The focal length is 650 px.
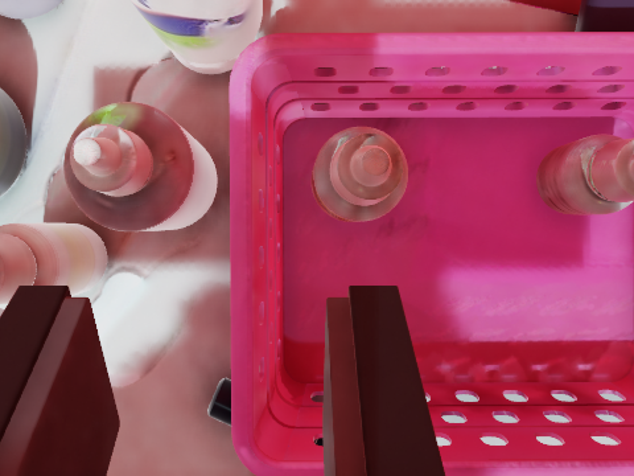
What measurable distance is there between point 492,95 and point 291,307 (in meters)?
0.101

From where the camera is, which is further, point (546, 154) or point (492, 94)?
point (546, 154)

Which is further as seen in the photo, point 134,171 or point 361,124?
point 361,124

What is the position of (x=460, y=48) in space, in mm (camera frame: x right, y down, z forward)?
(39, -52, 179)

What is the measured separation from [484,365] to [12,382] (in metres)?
0.195

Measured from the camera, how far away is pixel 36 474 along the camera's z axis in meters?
0.069

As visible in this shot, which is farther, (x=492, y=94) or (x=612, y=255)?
(x=612, y=255)

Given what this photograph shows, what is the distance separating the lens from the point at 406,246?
23.8cm

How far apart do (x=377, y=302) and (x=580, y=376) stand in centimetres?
18.5

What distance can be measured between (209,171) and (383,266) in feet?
0.237

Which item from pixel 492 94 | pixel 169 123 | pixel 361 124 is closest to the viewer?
pixel 169 123

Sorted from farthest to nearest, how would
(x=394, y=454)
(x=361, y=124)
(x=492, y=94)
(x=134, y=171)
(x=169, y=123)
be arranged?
(x=361, y=124) → (x=492, y=94) → (x=169, y=123) → (x=134, y=171) → (x=394, y=454)

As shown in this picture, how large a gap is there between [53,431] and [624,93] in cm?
20.5

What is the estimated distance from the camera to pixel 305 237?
0.777 feet

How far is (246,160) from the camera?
177 mm

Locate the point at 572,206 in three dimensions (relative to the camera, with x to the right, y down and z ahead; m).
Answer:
(0.084, -0.010, 0.216)

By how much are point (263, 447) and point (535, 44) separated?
0.442 ft

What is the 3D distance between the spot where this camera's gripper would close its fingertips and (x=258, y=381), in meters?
0.097

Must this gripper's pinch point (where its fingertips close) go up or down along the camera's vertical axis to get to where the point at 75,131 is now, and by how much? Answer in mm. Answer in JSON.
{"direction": "up", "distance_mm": 47}

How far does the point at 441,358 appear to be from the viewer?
0.239 m

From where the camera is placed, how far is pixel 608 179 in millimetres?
191

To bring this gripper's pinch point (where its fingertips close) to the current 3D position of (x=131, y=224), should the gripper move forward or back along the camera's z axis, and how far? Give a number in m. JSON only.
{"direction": "forward", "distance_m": 0.082}

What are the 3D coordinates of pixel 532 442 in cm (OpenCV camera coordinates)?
(6.4, 6.1, 19.5)

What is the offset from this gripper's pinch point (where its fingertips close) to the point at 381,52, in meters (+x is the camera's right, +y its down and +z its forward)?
(0.032, -0.069, 0.084)

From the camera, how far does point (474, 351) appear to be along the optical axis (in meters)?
0.240

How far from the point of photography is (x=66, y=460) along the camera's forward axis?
78mm

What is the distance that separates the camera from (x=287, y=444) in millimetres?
192
